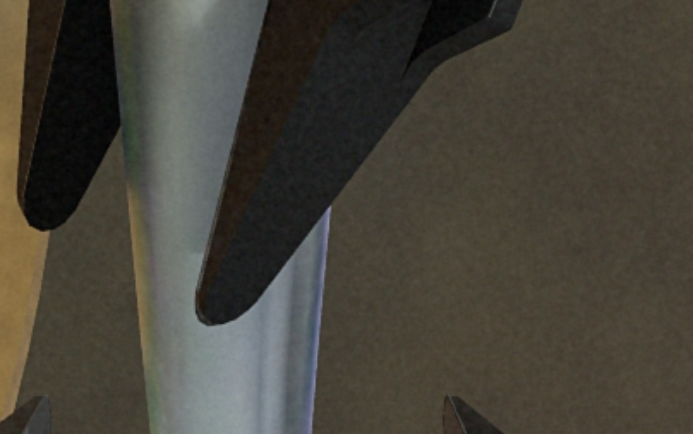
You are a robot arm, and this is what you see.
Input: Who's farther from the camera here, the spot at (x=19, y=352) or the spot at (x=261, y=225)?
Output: the spot at (x=19, y=352)
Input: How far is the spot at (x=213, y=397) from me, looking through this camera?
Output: 15.0 centimetres
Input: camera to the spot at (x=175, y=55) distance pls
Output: 12.7 centimetres
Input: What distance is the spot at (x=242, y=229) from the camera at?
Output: 12.5 centimetres
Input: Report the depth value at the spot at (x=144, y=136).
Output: 13.4 centimetres
